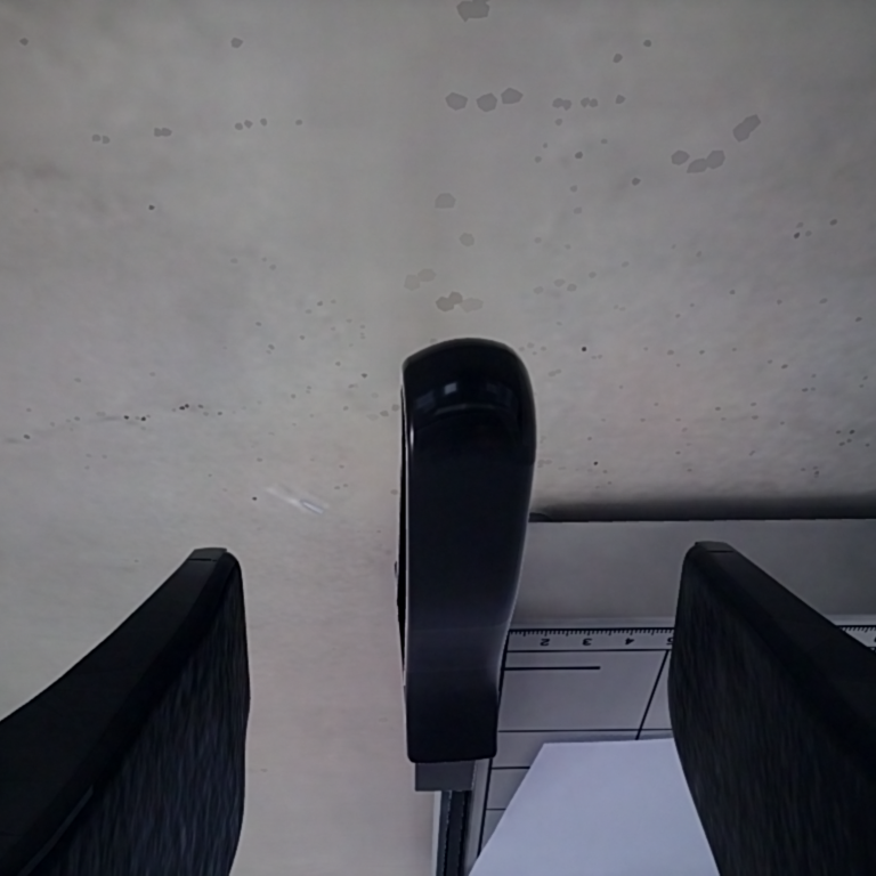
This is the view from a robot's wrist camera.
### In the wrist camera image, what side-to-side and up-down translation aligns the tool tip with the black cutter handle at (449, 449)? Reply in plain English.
In the wrist camera view, aligning the jaws with the black cutter handle at (449, 449) takes a move of 0 mm left and 12 mm up.

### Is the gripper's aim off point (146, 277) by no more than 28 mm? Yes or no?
No

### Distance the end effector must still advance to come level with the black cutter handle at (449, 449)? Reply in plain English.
The fingertips would come level with the black cutter handle at (449, 449) after a forward move of 25 mm.

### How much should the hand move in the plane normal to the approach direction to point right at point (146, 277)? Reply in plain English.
The sideways and vertical offset from the gripper's axis to point (146, 277) is 59 mm left and 18 mm up.

